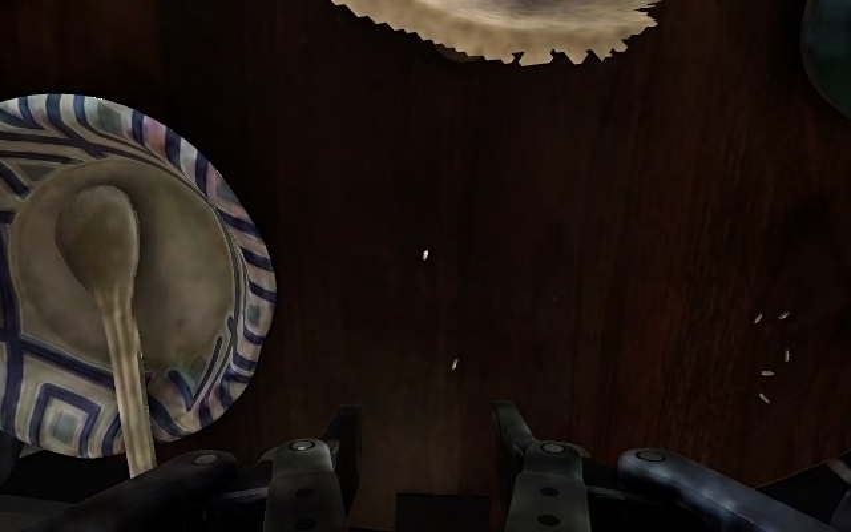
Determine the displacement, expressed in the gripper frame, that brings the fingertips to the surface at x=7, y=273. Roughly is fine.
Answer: left 19 cm, up 5 cm and forward 7 cm
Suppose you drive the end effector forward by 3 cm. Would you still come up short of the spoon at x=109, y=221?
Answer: yes
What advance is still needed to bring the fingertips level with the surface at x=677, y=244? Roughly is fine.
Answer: around 8 cm
